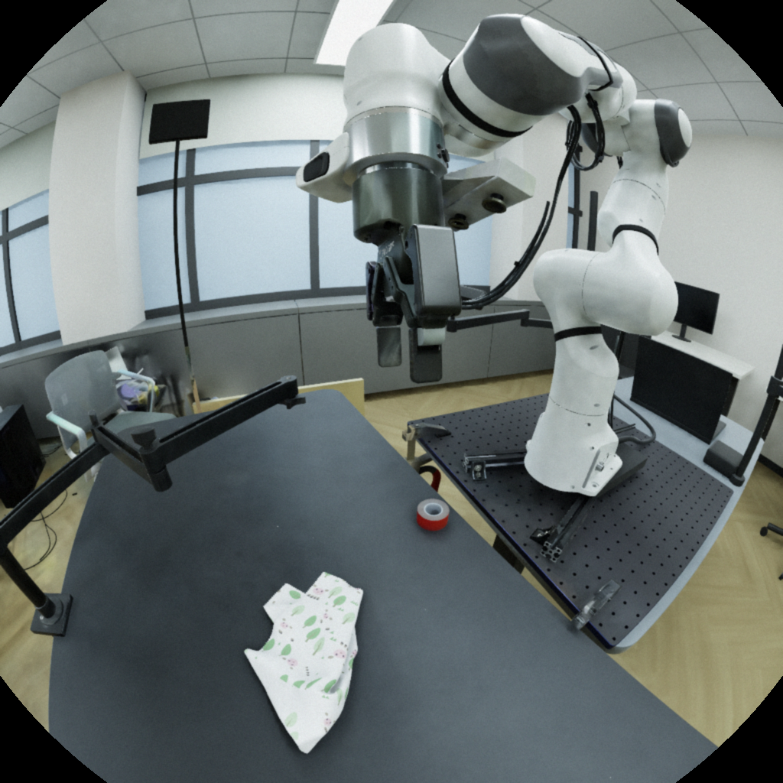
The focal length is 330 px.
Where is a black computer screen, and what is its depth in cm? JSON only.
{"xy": [680, 401], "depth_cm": 76.9}
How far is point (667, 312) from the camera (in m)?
0.318
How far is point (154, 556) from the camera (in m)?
0.389
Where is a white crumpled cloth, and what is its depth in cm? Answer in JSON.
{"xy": [318, 639], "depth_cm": 29.5}
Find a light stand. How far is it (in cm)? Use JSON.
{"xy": [191, 125], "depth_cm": 87.6}
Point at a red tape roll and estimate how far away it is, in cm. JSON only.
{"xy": [427, 524], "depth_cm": 49.0}
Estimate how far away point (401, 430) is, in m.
2.209
